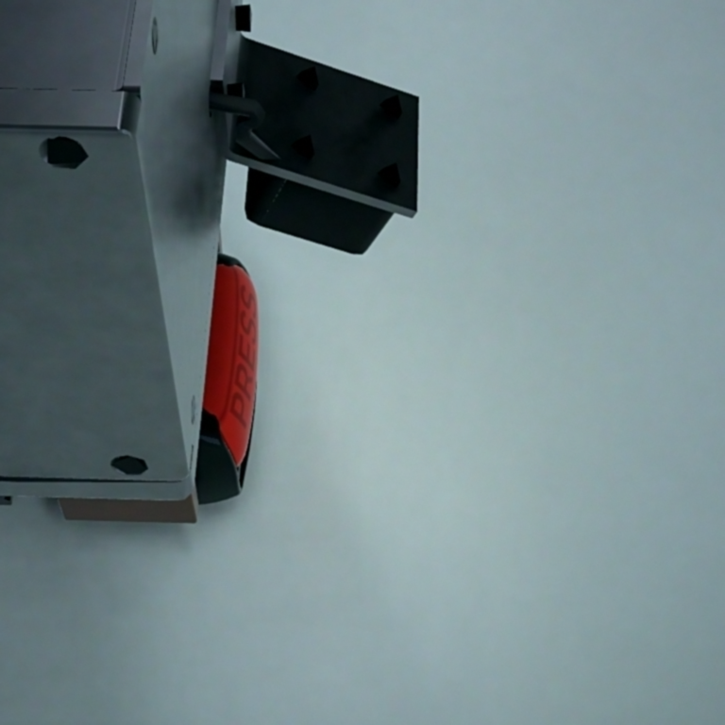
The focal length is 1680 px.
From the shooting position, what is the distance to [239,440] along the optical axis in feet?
1.11

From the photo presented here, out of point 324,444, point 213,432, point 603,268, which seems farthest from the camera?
point 603,268

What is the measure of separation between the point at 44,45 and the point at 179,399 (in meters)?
0.06

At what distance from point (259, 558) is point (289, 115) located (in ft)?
0.33

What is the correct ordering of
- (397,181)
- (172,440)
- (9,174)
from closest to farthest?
(9,174) < (172,440) < (397,181)

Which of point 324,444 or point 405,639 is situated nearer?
point 405,639

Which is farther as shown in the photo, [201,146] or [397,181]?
[397,181]

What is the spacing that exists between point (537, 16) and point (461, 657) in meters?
0.18

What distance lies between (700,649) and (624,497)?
37mm

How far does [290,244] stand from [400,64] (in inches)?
2.56

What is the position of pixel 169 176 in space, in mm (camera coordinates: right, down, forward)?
(-25, -24, 219)

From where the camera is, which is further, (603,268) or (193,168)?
(603,268)

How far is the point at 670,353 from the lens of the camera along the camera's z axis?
0.38 meters

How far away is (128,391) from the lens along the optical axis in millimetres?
231

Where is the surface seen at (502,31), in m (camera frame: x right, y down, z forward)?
(0.036, -0.086, 0.436)

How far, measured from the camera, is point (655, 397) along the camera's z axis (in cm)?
37.2

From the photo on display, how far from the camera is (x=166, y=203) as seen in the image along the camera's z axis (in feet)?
0.71

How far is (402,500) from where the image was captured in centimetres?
35.5

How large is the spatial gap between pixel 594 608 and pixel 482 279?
86 millimetres

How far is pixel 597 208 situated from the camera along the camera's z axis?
40.3 cm

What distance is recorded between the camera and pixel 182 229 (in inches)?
9.22

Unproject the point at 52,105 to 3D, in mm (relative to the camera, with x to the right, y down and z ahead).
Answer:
(-35, -29, 190)

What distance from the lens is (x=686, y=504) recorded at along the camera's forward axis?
0.36 meters
